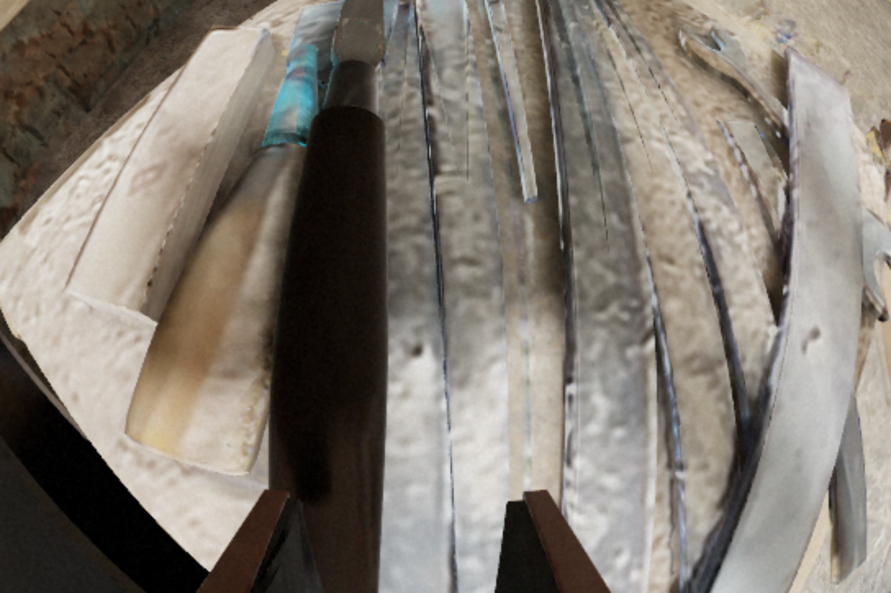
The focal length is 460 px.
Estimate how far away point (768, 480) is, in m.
0.11
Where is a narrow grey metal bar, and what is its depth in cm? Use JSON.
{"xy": [449, 141], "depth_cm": 16.5}
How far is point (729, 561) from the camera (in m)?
0.10
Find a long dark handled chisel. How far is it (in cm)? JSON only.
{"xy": [336, 421], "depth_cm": 10.3}
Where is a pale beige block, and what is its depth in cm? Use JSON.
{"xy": [187, 123], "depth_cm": 15.3}
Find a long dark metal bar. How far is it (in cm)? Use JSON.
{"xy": [601, 267], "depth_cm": 14.4}
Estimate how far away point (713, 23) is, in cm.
21.8
